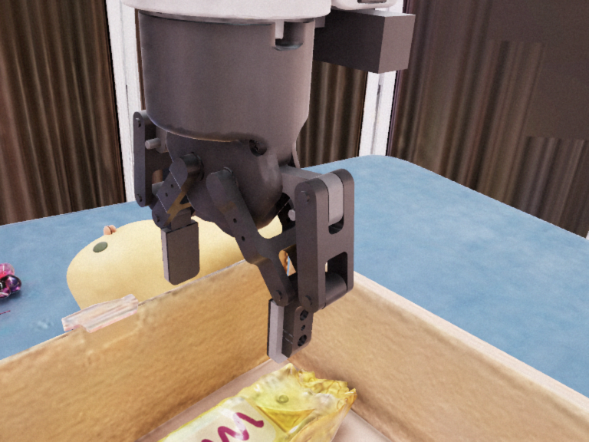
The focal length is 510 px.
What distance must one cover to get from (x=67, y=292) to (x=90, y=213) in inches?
7.56

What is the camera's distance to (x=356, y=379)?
400 millimetres

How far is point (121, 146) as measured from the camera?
1075mm

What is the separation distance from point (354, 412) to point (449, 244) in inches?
13.20

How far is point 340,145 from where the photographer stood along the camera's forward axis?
3.885ft

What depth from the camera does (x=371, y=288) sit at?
373mm

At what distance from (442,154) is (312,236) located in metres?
1.058

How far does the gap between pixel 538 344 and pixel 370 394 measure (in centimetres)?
21.1

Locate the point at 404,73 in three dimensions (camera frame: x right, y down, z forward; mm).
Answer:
(241, -323, 1122)

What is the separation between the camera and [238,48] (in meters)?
0.193

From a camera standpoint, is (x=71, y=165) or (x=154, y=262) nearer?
(x=154, y=262)

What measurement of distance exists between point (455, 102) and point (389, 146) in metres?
0.173

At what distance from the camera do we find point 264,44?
0.642 ft

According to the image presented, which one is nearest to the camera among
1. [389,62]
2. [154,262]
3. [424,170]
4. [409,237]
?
[389,62]

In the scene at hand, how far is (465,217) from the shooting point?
0.756 metres

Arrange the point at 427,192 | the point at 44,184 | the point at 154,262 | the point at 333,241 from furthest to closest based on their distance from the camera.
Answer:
the point at 44,184 > the point at 427,192 > the point at 154,262 > the point at 333,241

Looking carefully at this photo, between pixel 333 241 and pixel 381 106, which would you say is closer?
pixel 333 241

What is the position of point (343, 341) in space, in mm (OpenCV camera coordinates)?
(38, 94, 403)

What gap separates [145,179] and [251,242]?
97mm

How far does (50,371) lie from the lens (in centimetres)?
31.0

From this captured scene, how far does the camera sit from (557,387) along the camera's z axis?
0.292m

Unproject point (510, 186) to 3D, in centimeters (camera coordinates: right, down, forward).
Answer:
(51.4, -8.3, 122.2)

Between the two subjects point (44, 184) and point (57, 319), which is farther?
point (44, 184)
